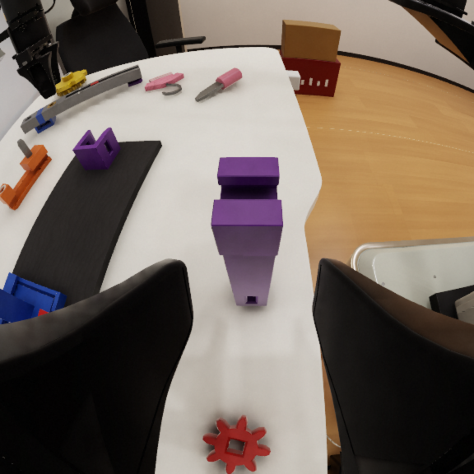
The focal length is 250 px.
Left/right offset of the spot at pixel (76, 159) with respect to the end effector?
8.1 inches to the left.

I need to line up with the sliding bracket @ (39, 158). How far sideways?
10.6 inches to the left.

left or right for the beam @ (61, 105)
Left.

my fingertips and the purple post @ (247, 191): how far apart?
1.3 inches.

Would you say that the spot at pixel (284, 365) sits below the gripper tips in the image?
Yes.

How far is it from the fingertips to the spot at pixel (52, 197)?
9.9 inches.

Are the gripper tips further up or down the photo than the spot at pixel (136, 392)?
Up.

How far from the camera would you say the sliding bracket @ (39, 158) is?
8.8 inches.

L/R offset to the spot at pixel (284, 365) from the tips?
0.8 inches to the right.

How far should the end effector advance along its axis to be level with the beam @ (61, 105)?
10.4 inches.

